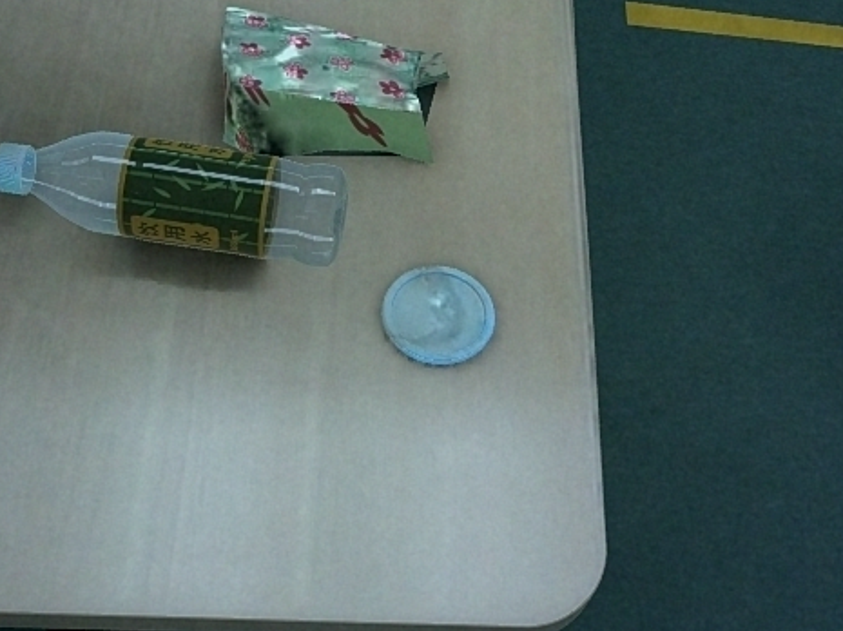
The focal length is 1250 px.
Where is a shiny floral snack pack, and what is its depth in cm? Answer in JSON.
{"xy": [281, 60], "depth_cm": 83.6}
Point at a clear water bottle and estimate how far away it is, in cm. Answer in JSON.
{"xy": [283, 209], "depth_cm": 75.0}
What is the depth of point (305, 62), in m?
0.838
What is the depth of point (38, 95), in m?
0.837
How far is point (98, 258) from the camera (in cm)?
77.9
